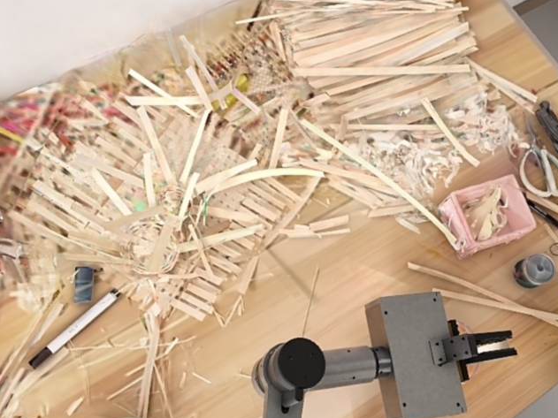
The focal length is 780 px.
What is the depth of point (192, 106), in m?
1.179
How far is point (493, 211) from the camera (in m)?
1.148
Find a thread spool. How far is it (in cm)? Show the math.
Position in the image: (526, 277)
Endpoints: (515, 280), (553, 262)
Apparent size = √((553 − 515)² + (280 − 262)²) = 42 px
Physical size ≈ 6.2 cm
Depth = focal length × physical size ÷ apparent size = 780 × 6.2 ÷ 42 = 115.1 cm
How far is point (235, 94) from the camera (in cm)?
120.0
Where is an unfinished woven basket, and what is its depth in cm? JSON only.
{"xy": [195, 190], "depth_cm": 111.3}
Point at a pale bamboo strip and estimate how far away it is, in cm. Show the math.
Position in the image: (395, 186)
Endpoints: (303, 118), (454, 236)
Apparent size = √((454 − 303)² + (236 − 118)²) = 192 px
Physical size ≈ 28.9 cm
Depth = focal length × physical size ÷ apparent size = 780 × 28.9 ÷ 192 = 117.4 cm
